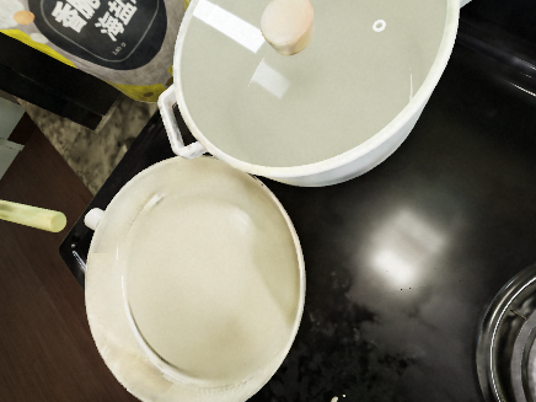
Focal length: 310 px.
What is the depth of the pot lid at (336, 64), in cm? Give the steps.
True span ≈ 24.0 cm
Edges: (173, 64), (444, 64)
Apparent span = 444 − 173 = 271 px
Depth = focal length × true span / apparent span = 310 × 24.0 / 271 = 27.5 cm
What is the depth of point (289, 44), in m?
0.25
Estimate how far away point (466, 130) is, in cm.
32.4
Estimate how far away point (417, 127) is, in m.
0.34
